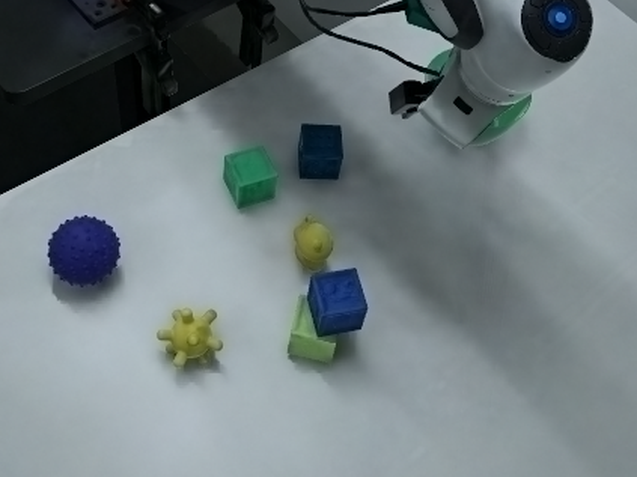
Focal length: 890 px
1. Not the pixel distance, the real one: how far is the surface at x=470, y=14 from the yellow knobbed toy at x=187, y=343? In centimetres, please. Just the number.
48.5
2. The dark blue cube at x=312, y=163 is less than 59cm from camera, true? Reply YES or NO.
NO
3. Please estimate how far the purple ball at x=92, y=249 lies from the dark blue cube at x=312, y=163. In centimetres, please. Just the number.
31.6
4. What depth would a depth sensor at the camera report for the surface at x=71, y=161? In centimetres, please. Just the number.
118.5
5. Report the point-to-point distance between the light green cube at x=303, y=322 and the surface at x=589, y=130. In centimetres, please. Just the number.
56.7
6. Distance of the surface at x=503, y=382 relative to the surface at x=544, y=140? In centimetres, please. Just the number.
39.5
